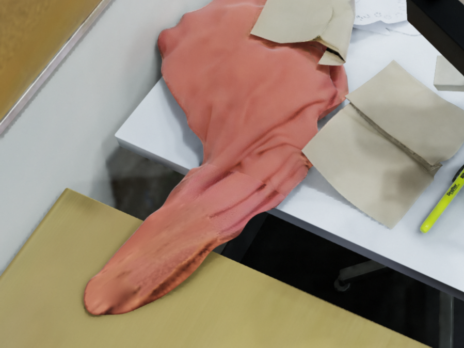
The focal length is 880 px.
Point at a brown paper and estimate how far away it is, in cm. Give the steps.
Pixel: (352, 147)
Edge pixels: (345, 105), (434, 177)
Apparent span = √((434 − 345)² + (177 − 105)²) = 114 px
Real span ≈ 16.0 cm
Depth = focal length × real span ÷ apparent span = 880 × 16.0 ÷ 114 = 123.5 cm
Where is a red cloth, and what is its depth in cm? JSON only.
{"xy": [256, 169], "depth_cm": 116.3}
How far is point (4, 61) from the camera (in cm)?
110.6
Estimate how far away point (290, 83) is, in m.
1.224
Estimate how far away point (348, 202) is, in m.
1.191
